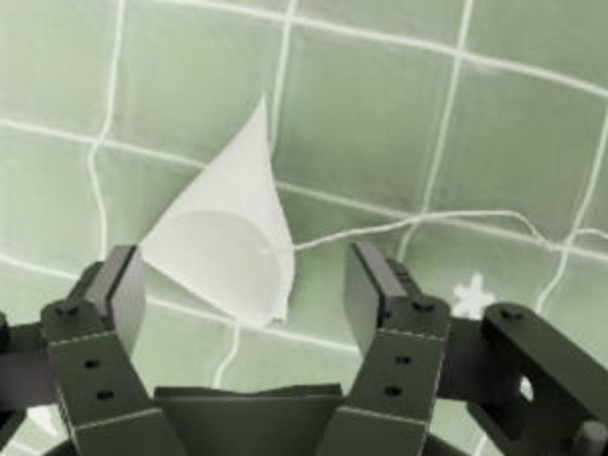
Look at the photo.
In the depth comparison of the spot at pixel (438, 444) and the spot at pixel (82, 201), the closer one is the spot at pixel (438, 444).
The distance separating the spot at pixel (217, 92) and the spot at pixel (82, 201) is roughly 0.059m.
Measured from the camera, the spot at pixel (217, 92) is 0.158m away.
